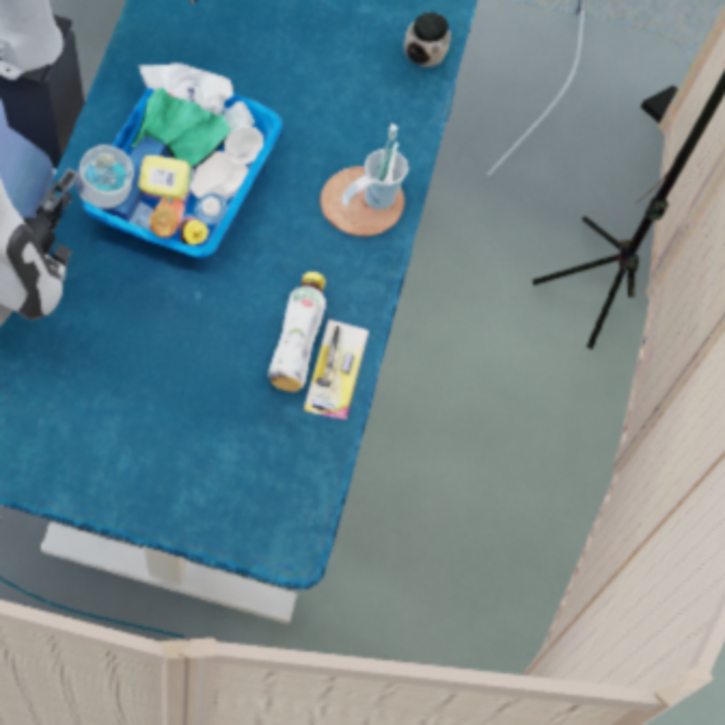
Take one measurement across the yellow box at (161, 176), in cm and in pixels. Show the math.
True size ≈ 10.1 cm
Edges: (140, 173), (191, 181)
Size in the image = √((191 - 140)² + (181 - 173)²) = 52 px
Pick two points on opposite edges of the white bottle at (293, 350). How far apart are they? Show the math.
True size ≈ 20.6 cm
Edges: (283, 390), (311, 283)
Size in the image = √((311 - 283)² + (390 - 283)²) = 111 px
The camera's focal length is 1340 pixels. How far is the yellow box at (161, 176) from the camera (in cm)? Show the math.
Distance from the camera = focal length · true size / size in the image = 1340 · 10.1 / 52 = 260.3 cm
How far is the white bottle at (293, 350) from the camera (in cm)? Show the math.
Distance from the camera = focal length · true size / size in the image = 1340 · 20.6 / 111 = 248.7 cm
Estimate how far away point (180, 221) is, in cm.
247.5
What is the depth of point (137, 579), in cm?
309.6
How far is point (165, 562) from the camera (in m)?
2.936
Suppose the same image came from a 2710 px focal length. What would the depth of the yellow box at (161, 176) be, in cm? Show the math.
Distance from the camera = focal length · true size / size in the image = 2710 · 10.1 / 52 = 526.4 cm
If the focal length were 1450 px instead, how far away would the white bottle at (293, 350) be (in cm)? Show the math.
Distance from the camera = focal length · true size / size in the image = 1450 · 20.6 / 111 = 269.1 cm
